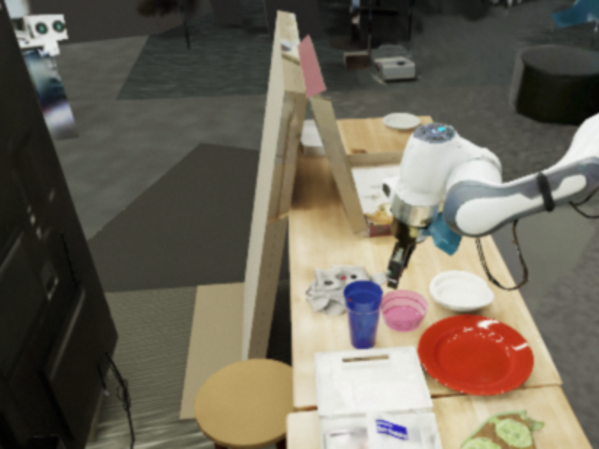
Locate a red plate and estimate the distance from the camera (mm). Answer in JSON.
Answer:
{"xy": [469, 346], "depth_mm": 1362}

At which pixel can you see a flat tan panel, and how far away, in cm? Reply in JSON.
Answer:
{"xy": [225, 335], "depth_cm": 283.3}

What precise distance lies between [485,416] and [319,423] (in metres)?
0.343

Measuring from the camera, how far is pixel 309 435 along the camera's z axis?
3.900ft

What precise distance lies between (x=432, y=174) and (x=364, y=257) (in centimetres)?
69.8

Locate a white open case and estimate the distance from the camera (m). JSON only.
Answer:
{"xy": [363, 381], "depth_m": 1.296}

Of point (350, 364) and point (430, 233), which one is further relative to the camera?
point (350, 364)

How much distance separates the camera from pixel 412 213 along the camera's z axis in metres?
1.086

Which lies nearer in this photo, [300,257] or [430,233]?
[430,233]

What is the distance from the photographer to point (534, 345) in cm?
135.8

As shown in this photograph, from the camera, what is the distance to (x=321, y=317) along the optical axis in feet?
4.896

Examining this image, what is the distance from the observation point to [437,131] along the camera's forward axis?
1033 millimetres

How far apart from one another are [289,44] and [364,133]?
478mm

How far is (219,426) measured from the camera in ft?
5.352

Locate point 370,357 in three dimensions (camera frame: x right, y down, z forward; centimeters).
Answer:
(16.4, 30.5, 136.4)

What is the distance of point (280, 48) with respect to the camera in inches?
81.85

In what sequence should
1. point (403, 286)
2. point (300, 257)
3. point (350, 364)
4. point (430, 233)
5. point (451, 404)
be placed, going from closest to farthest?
point (430, 233) → point (451, 404) → point (350, 364) → point (403, 286) → point (300, 257)

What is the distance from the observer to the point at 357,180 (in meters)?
2.075

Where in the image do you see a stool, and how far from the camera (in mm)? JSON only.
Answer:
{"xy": [234, 407], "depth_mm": 1684}

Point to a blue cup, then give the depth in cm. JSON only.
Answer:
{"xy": [360, 322], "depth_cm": 133.0}

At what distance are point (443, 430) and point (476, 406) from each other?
0.101m

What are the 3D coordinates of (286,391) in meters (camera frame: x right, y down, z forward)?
(-0.036, 0.482, 1.720)
